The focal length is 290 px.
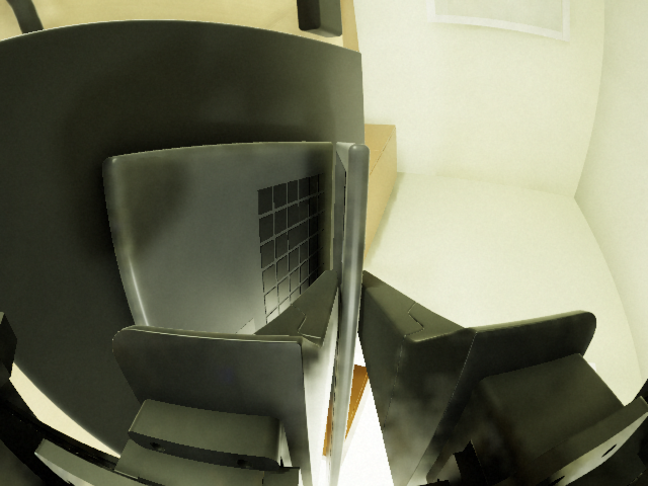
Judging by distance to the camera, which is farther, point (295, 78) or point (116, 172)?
point (295, 78)

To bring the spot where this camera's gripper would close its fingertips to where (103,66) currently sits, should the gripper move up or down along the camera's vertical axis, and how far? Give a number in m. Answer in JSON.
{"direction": "up", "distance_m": 0.087}

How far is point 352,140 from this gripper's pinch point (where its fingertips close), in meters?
0.32

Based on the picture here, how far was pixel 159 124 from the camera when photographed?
0.379 feet

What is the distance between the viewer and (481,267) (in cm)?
145.2

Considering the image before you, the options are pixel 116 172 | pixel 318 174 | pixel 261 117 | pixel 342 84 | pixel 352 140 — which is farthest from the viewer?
pixel 352 140

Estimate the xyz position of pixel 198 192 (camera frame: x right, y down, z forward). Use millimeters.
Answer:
(-61, -24, 131)

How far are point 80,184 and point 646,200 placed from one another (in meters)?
2.00

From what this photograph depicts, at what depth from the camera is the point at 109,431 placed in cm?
9.8

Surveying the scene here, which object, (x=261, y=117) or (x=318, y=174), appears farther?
(x=318, y=174)

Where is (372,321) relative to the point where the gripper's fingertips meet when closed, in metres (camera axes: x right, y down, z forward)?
(0.007, 0.006, -0.030)

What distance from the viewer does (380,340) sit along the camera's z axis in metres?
0.07

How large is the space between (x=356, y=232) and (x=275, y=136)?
0.16 m

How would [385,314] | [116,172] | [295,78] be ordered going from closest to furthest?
[385,314] → [116,172] → [295,78]

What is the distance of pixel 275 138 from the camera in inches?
8.37

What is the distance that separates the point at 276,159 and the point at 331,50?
0.603ft

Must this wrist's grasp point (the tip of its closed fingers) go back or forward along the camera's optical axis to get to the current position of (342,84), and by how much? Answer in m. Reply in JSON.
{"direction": "forward", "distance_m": 0.214}

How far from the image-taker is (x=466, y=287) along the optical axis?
1.37 meters

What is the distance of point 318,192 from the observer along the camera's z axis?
0.874 feet

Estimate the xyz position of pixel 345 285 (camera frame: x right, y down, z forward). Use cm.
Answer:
(0.6, 1.2, 8.2)

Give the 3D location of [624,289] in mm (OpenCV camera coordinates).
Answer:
(1732, 266, 1021)

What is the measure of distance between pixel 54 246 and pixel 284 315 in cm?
9.5

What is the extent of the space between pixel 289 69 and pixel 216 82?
0.09 metres

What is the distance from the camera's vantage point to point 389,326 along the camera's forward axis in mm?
63

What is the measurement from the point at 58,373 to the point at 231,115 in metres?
0.17

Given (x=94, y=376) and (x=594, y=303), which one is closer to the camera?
(x=94, y=376)

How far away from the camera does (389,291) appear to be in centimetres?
8.1
